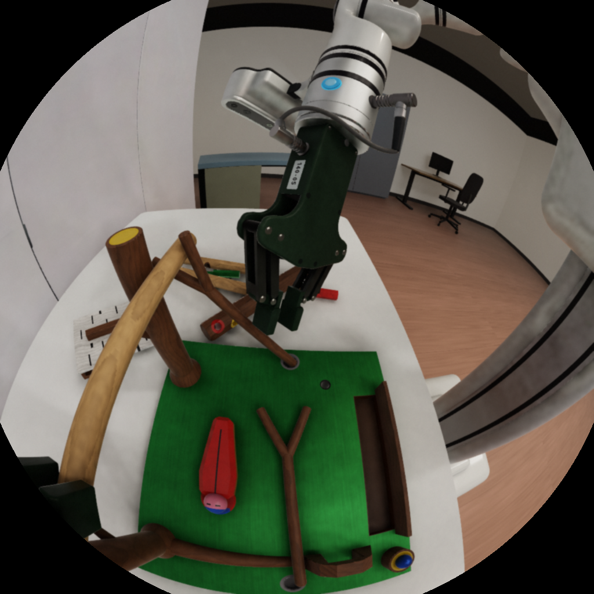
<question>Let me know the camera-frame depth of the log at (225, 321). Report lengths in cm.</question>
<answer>Estimated at 24.4 cm.</answer>
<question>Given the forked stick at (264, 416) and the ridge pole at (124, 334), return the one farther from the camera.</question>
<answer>The forked stick is further.</answer>
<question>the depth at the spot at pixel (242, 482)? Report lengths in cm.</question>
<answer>The depth is 13.0 cm.</answer>
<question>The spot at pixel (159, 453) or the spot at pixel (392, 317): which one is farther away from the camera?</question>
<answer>Probably the spot at pixel (392, 317).</answer>
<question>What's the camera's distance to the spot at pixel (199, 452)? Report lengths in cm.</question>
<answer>14.3 cm or so.</answer>
